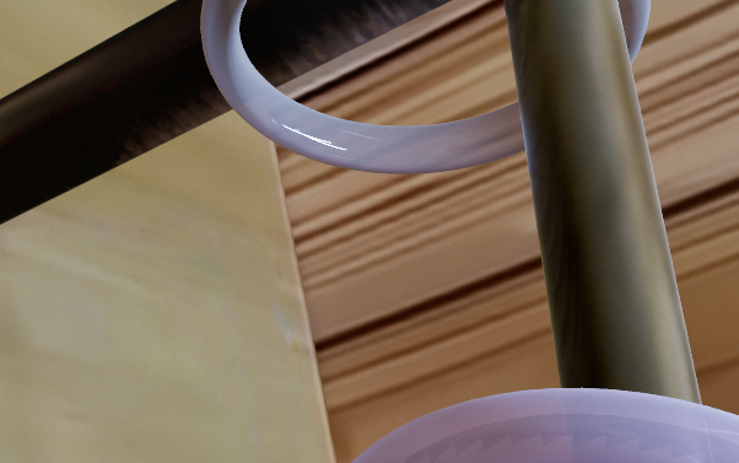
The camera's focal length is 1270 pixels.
sensor-to-translucent pale lavender bangle near (486, 143) distance (mm):
222
sensor-to-spot at (46, 16) distance (mm):
514
nearest to cam (the spot at (275, 206)|the lavender bangle bracelet near (607, 435)):
lavender bangle bracelet near (607, 435)
estimated depth of the spot at (329, 105) (mm):
660
estimated 3D distance, the spot at (46, 16) to the spot at (442, 43) (mm):
201
